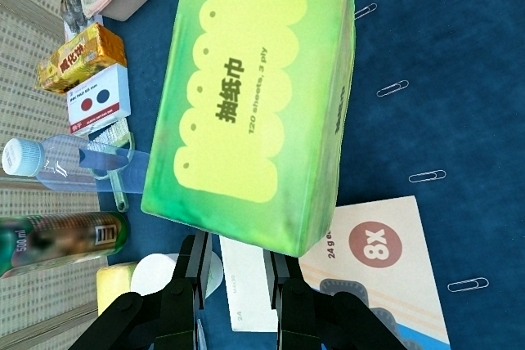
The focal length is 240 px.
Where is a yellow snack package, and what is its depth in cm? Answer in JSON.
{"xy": [74, 60], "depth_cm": 39.5}
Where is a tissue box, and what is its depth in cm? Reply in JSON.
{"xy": [227, 130], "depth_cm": 11.5}
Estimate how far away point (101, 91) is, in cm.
40.1
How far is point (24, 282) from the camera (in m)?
0.762
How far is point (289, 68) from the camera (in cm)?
10.6
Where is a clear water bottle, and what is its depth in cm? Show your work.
Location: (91, 163)
Edge pixels: (87, 191), (96, 142)
Span in the image = √((96 - 87)² + (191 - 142)²) = 50 px
Physical span ≈ 5.2 cm
Depth = focal length · physical span / span in the image = 240 · 5.2 / 50 = 25.0 cm
